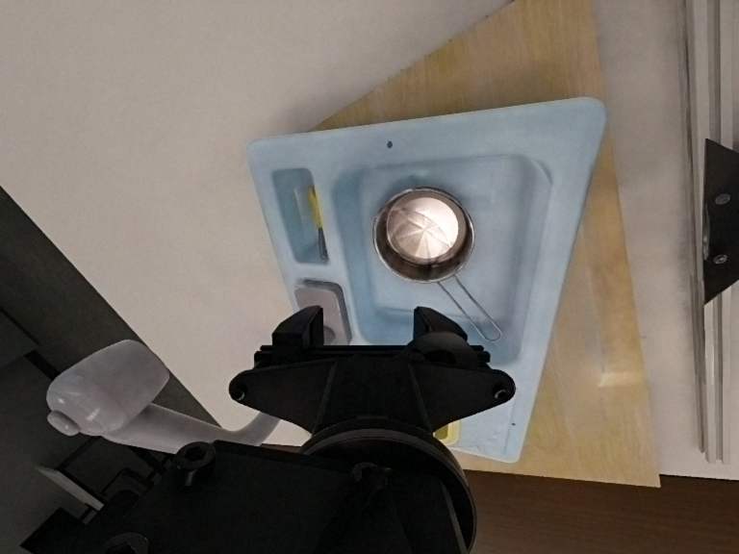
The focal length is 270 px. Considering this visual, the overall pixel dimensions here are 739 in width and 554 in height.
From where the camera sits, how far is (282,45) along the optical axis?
28.4 cm

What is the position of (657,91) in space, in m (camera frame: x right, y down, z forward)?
(0.229, -0.147, 0.218)

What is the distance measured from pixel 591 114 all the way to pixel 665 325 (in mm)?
279

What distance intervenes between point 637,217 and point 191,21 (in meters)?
0.503

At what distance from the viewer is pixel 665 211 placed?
0.253 metres

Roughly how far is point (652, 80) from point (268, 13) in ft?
1.133

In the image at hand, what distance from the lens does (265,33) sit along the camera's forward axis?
11.14 inches

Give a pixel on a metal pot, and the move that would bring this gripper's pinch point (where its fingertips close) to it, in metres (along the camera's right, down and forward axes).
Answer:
(413, 221), offset (0.046, -0.088, 0.131)

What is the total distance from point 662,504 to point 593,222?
543mm

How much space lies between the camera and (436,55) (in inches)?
9.45

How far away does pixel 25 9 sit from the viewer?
0.354 meters

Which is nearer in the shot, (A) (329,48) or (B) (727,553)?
(A) (329,48)

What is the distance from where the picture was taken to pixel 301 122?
0.316 metres

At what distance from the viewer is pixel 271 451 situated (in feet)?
0.155

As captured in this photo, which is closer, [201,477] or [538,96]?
[201,477]

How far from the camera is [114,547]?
0.025 meters

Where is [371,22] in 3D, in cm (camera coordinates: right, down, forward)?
(0.2, -23.4, 25.2)

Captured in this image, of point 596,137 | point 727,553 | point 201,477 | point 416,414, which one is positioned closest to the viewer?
point 201,477
